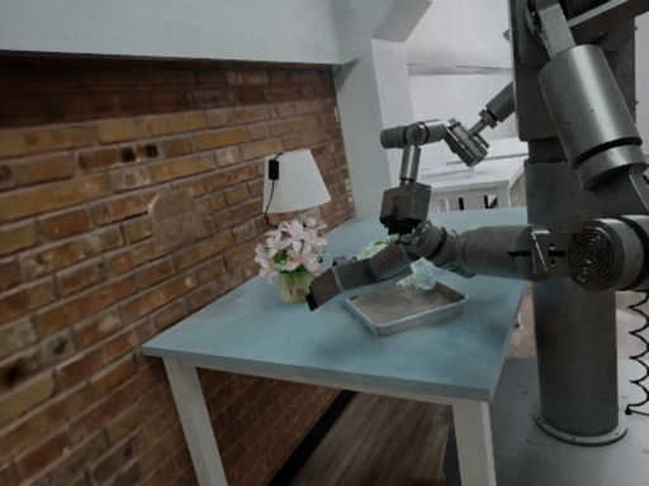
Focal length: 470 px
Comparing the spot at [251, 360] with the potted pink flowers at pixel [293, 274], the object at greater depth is the potted pink flowers at pixel [293, 274].
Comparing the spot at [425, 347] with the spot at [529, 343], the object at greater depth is the spot at [529, 343].
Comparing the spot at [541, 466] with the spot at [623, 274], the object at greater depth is the spot at [541, 466].
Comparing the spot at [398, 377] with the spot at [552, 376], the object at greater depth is the spot at [552, 376].
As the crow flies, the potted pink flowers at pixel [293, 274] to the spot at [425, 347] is 423 mm.
